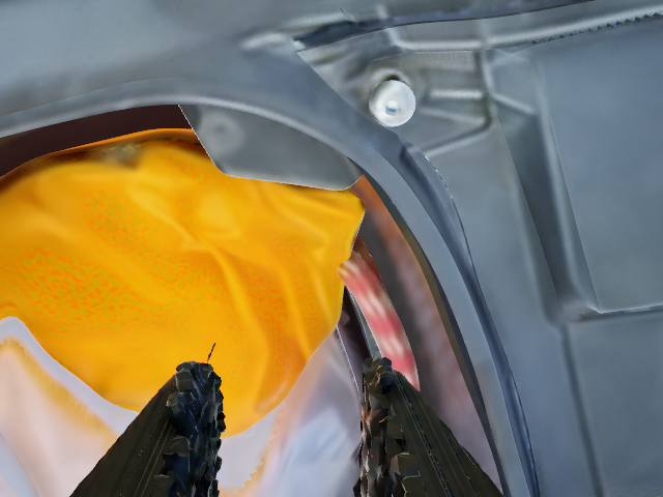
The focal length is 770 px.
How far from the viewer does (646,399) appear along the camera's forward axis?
241mm

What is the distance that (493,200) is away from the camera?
20.9 centimetres

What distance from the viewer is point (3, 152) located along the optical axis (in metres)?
0.270

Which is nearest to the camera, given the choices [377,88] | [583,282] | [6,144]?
[377,88]

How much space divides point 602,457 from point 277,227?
0.130 m

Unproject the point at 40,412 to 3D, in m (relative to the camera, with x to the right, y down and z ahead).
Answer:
(-0.086, 0.049, 0.229)

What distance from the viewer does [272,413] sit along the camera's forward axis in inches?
10.97

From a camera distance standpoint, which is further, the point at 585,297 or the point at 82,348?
the point at 82,348

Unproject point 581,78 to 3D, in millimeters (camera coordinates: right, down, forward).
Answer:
(59, -40, 182)

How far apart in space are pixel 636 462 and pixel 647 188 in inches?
4.17

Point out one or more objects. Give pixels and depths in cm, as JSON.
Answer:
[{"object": "screw", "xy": [395, 112], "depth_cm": 18.6}]

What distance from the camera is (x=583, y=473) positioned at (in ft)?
0.847

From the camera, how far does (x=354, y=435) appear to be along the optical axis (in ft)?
1.016

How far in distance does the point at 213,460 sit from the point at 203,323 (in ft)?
0.513

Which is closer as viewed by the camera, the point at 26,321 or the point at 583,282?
the point at 583,282

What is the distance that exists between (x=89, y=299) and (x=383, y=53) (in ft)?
0.414

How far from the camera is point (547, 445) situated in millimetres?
254

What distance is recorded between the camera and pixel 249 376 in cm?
25.2
